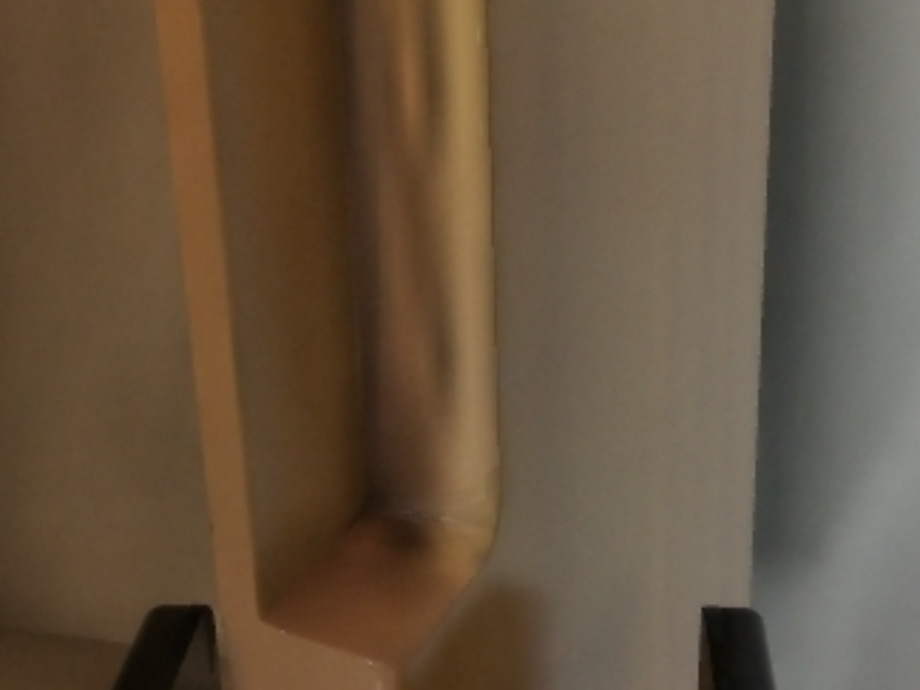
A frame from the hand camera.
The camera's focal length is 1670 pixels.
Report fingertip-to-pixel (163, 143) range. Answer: 85 millimeters
